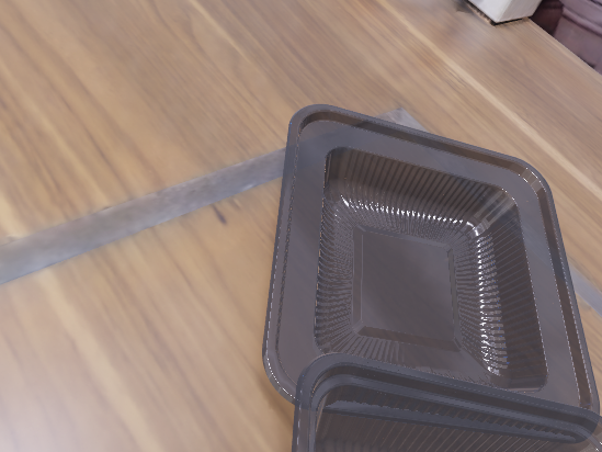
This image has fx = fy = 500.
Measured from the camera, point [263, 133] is 30cm away.
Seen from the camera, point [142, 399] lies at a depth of 19cm.
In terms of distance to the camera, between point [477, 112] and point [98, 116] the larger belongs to point [477, 112].
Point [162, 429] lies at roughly 18cm from the camera.
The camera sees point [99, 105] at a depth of 28cm.
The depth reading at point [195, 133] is 29cm.
